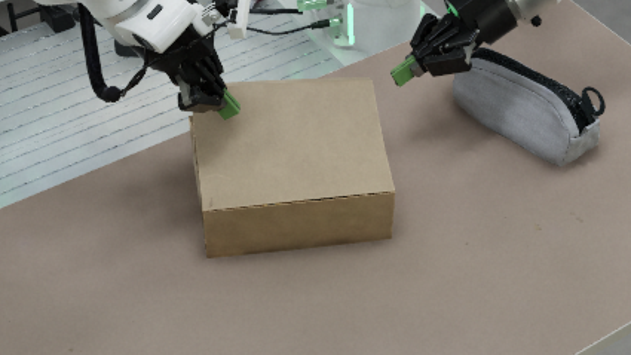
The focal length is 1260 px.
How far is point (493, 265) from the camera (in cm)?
160.7
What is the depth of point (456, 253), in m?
1.619
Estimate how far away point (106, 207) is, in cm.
165.8
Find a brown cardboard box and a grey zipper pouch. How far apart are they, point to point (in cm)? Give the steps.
Brown cardboard box: at (322, 118), depth ≈ 163.4 cm
Grey zipper pouch: at (542, 113), depth ≈ 172.7 cm
Offset in the image plane ≈ 29.9 cm
Depth offset = 172.7 - 163.4 = 9.3 cm
Straight-line distance = sqrt(offset in the image plane^2 + depth offset^2) = sqrt(29.9^2 + 9.3^2) = 31.3 cm
